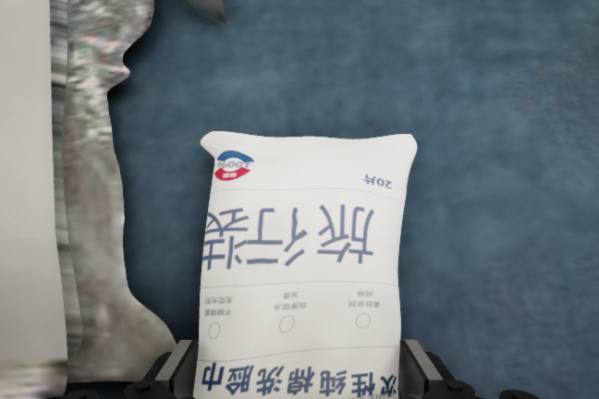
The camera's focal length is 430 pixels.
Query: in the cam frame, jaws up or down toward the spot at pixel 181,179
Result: up
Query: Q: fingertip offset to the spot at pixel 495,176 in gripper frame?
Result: right by 11 cm, up by 8 cm, forward by 6 cm
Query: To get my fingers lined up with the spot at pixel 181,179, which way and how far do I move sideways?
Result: left by 6 cm
